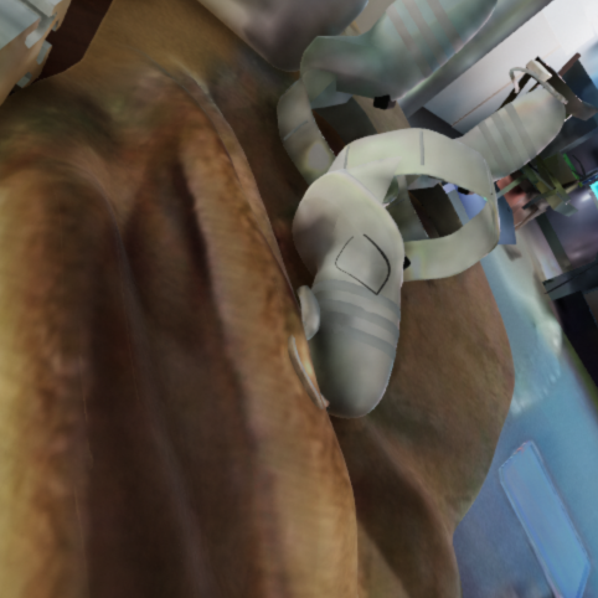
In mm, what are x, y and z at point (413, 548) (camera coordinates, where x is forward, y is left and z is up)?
(170, -45, -99)

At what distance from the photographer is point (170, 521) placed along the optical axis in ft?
0.313

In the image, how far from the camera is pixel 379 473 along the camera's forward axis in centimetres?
17.9

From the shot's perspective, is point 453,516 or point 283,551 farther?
point 453,516

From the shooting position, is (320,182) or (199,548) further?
(320,182)

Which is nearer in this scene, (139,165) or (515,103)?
(139,165)

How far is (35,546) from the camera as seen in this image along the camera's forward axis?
87 millimetres

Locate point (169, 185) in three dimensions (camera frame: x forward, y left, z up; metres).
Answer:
(0.169, 0.049, 0.043)

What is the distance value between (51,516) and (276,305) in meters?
0.083

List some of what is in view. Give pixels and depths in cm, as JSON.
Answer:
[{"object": "white vr controller", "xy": [346, 302], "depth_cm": 17.4}]

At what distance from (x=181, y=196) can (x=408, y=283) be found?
182 millimetres

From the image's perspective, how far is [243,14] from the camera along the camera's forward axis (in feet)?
0.858

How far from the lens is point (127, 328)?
0.108m

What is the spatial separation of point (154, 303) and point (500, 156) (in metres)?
0.249

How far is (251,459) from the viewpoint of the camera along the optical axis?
0.458 ft

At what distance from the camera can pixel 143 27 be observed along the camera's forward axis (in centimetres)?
22.4

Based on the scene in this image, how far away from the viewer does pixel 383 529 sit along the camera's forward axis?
167mm

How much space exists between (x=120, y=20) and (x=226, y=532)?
22.9cm
